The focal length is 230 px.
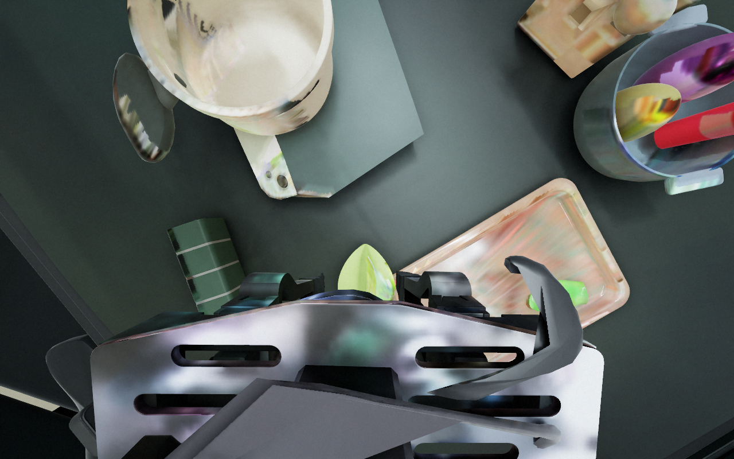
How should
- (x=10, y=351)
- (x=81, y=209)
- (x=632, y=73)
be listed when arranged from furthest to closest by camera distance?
(x=10, y=351), (x=81, y=209), (x=632, y=73)

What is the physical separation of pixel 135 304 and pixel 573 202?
0.470m

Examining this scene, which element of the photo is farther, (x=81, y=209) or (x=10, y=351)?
(x=10, y=351)

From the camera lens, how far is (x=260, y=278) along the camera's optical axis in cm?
10.8

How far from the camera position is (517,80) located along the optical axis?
0.233 metres

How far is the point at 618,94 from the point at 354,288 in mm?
276

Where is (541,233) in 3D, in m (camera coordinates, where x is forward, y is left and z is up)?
(0.242, -0.181, -0.004)

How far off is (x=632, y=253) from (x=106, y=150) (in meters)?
0.559

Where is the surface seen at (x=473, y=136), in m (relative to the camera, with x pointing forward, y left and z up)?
(0.237, -0.109, 0.095)

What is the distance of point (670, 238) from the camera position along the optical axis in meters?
0.244

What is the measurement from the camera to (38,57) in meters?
0.233

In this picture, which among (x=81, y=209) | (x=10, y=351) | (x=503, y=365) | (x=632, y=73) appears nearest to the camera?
(x=503, y=365)

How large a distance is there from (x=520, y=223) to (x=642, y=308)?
165mm

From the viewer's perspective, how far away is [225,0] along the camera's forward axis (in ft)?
0.606

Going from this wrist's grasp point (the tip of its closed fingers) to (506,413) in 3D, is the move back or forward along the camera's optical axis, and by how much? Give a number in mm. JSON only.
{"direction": "back", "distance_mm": 116}

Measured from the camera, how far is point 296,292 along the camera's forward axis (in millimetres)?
125

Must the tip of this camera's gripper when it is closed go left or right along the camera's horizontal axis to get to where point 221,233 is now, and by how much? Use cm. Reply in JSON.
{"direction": "left", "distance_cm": 13.9}

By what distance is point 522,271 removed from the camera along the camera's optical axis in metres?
0.050

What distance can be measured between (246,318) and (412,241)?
0.198m

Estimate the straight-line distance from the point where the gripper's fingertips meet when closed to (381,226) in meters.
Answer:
0.077

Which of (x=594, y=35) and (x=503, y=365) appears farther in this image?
(x=594, y=35)

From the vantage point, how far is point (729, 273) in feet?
0.808

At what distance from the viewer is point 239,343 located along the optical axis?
66 millimetres

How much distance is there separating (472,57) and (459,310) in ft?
0.840

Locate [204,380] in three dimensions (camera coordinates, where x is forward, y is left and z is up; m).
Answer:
(0.067, 0.047, -0.043)

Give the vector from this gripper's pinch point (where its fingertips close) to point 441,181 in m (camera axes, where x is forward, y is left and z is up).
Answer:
(0.056, -0.082, 0.091)
